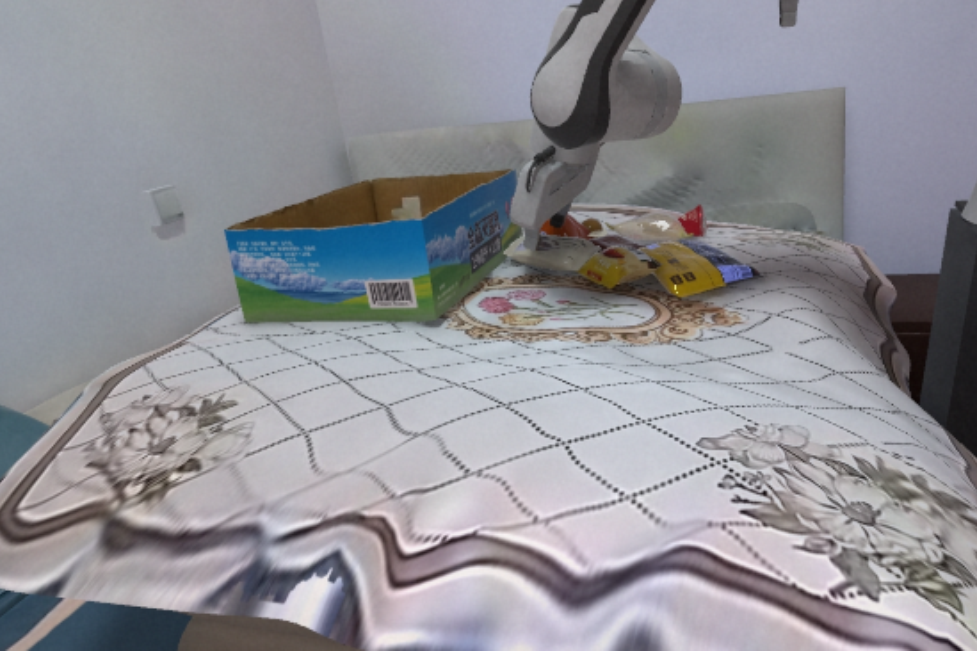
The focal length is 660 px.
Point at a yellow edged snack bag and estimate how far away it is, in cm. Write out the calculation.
Position in the image: (659, 221)
Endpoints: (606, 226), (683, 226)
Size in pixels = 683 - 606 = 77 px
Physical size ≈ 11.0 cm
Depth = focal length * physical size / size in pixels = 660 * 11.0 / 77 = 94.3 cm
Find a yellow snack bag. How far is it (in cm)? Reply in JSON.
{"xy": [621, 260], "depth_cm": 81.5}
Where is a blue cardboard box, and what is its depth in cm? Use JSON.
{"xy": [392, 251], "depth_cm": 69.0}
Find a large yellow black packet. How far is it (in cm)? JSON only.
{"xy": [687, 258], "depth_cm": 82.6}
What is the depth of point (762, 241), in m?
0.929
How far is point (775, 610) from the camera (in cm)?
35.0
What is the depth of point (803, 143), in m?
1.820
